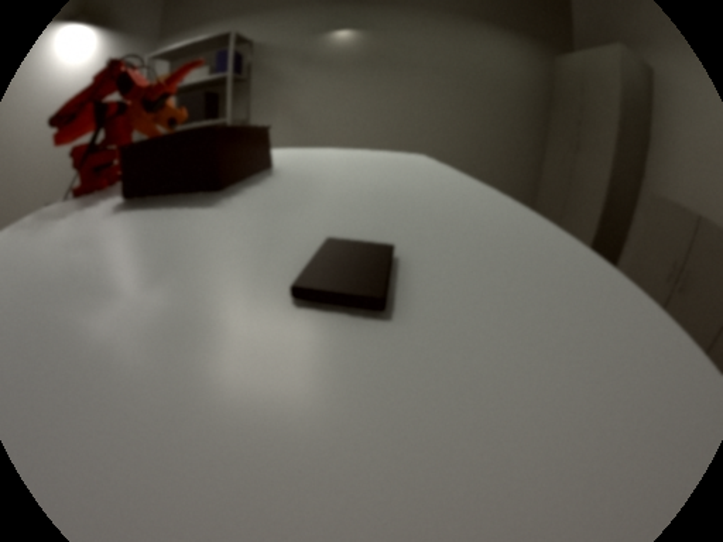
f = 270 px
> Am I right that the dark red block at <191, 148> is closer to the camera than point <499, 251>, or not?
1. No
2. Yes
1
> Point <490, 244>: how much farther than point <620, 305>?
1. 2.0 cm
2. 4.1 cm
3. 18.3 cm
4. 8.7 cm
2
> From this vantage point, how far off is point <540, 325>?
1. 12.9 cm
2. 6.4 cm
3. 3.1 cm
4. 26.1 cm
2
> If I'm looking through this camera, how far away is point <482, 411>?
1. 4.2 cm
2. 15.6 cm
3. 10.1 cm
4. 6.5 cm
1
